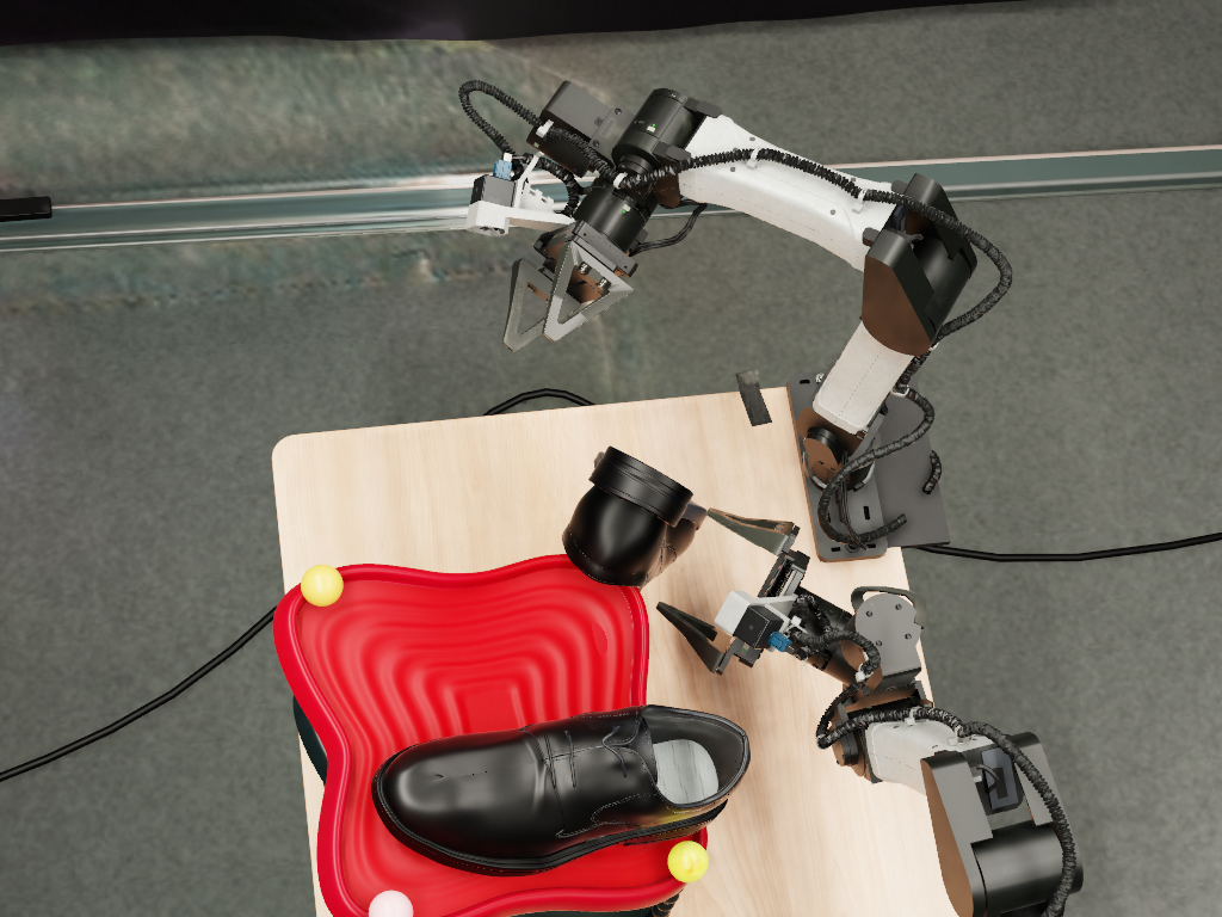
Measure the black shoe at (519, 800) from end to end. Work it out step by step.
Actual size: about 28.5 cm
Endpoints: (384, 824), (750, 760)
Apparent size = sqrt((750 - 384)^2 + (824 - 760)^2) = 372 px
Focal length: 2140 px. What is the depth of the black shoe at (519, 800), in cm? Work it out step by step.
Depth = focal length * actual size / apparent size = 2140 * 28.5 / 372 = 164.0 cm
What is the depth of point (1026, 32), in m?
3.200
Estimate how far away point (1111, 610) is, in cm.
284.9
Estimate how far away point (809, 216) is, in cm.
173.7
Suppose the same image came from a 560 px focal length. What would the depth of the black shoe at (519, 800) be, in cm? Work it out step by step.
Depth = focal length * actual size / apparent size = 560 * 28.5 / 372 = 42.9 cm
